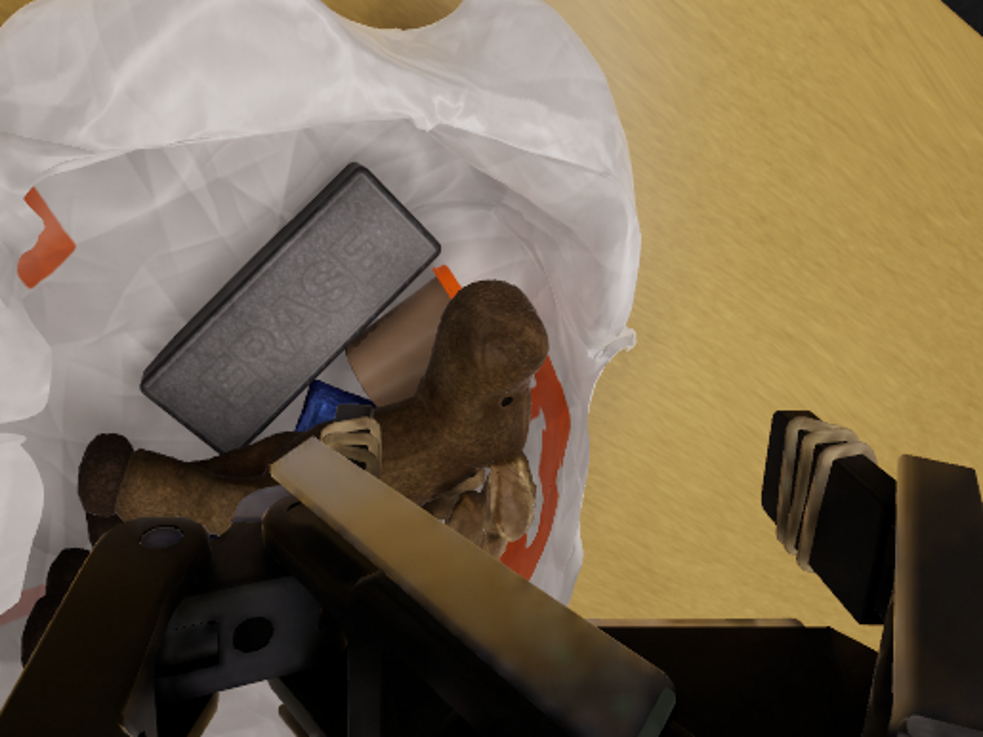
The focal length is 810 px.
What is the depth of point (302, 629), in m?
0.109
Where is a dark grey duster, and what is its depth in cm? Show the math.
Location: (319, 294)
Endpoints: (179, 421), (398, 202)
Apparent size = sqrt((398 - 179)^2 + (421 - 202)^2) = 310 px
True size: about 12.3 cm
Depth = focal length * true size / apparent size = 810 * 12.3 / 310 = 32.1 cm
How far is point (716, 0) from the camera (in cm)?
37.3
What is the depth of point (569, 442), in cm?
36.9
